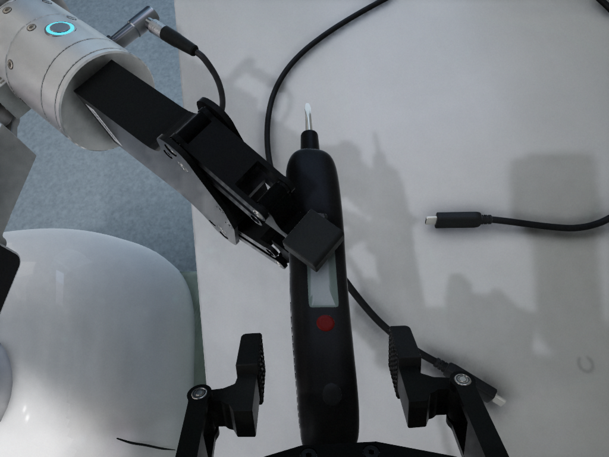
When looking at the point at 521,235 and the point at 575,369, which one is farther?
the point at 521,235

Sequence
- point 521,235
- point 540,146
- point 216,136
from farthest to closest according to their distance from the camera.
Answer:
point 540,146
point 521,235
point 216,136

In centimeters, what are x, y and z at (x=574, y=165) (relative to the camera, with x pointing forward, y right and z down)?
(32.3, 19.3, -4.5)

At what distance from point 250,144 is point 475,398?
0.878ft

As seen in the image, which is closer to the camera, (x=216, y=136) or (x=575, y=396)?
(x=216, y=136)

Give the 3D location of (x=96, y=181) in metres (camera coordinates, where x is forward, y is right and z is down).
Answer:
(1.231, -0.568, -0.129)

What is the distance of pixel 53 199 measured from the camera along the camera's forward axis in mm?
1222

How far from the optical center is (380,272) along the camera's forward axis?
0.307 meters

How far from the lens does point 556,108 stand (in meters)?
0.341

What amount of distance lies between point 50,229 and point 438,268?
2.354 feet

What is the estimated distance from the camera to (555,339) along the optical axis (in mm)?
281

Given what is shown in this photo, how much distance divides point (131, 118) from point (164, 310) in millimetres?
692

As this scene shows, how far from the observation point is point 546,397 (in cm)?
27.0

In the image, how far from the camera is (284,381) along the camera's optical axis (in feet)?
0.942

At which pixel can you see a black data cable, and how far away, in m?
[454,219], 0.303 m

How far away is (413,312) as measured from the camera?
295mm

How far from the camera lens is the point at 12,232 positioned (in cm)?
76.6

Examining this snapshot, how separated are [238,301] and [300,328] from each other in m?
0.144
